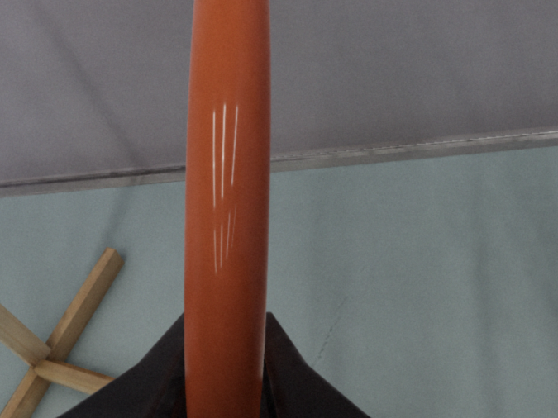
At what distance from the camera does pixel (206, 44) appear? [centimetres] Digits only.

5.1

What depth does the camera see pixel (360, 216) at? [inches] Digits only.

26.6

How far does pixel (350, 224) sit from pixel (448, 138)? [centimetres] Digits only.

15.5

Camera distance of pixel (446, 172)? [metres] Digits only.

0.679

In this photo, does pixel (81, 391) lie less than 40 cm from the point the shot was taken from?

No

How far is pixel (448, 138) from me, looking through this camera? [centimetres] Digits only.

72.3

